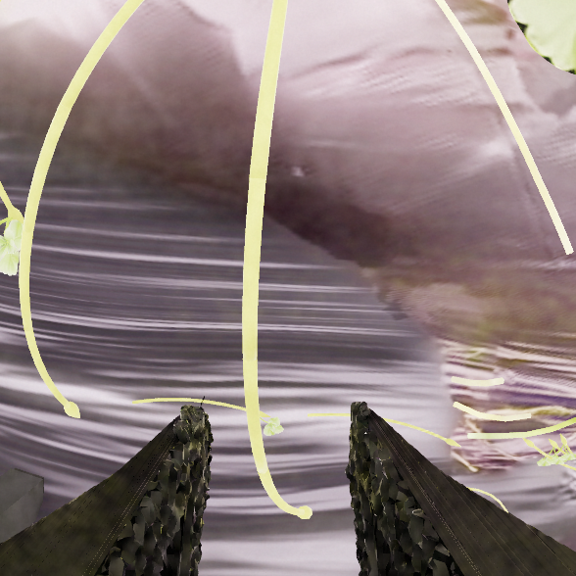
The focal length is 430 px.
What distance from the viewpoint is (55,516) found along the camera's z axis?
4.6 centimetres

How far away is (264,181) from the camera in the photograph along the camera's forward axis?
0.09 meters

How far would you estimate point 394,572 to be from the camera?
0.228ft

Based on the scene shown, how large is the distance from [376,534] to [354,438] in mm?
22

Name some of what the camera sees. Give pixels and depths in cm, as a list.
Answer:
- yellow green runner [265,93]: 8.8 cm

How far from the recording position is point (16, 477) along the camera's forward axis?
0.36 meters

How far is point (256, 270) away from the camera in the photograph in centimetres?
9.2

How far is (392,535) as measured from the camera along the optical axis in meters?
0.06

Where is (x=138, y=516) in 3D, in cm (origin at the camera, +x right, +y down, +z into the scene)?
(-2.0, 3.1, 5.0)

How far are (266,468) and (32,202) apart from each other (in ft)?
0.34

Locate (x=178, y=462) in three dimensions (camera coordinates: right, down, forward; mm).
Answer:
(-19, 31, 70)

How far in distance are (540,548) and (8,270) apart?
0.20 meters

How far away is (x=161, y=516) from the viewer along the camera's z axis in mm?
58

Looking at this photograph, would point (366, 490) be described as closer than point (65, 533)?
No

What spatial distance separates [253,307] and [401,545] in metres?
0.06

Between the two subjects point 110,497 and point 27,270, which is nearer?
point 110,497

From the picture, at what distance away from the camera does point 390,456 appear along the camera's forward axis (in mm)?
68

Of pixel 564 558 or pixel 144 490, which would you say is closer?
pixel 564 558
